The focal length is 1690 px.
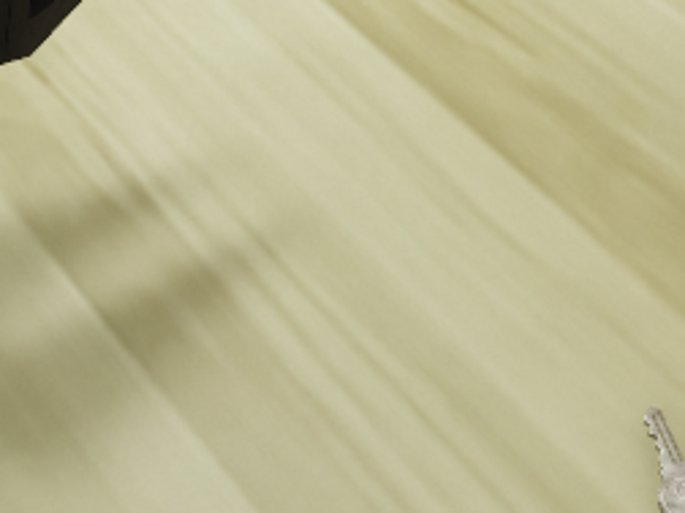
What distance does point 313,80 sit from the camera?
549 millimetres

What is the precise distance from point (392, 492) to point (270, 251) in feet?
0.30

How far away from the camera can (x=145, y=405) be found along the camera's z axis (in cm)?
46.7

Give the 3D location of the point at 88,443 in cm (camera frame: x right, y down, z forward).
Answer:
(-6.9, 5.1, 46.0)

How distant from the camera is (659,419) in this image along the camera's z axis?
44.7 centimetres

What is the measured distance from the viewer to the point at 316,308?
48.5 cm

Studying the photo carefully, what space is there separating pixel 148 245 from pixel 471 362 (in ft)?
0.35

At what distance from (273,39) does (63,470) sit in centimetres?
17.9

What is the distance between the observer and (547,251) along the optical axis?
0.49m

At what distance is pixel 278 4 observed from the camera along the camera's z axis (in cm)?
57.6

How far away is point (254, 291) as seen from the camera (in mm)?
491

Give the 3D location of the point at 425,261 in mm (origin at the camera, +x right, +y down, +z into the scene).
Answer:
(24, 1, 493)

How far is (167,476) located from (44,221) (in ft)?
0.35

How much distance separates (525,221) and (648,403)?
7.2cm

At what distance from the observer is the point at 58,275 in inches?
19.75

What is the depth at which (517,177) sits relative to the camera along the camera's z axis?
51.2cm

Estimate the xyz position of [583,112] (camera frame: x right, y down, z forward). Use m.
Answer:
(0.074, -0.045, 0.528)
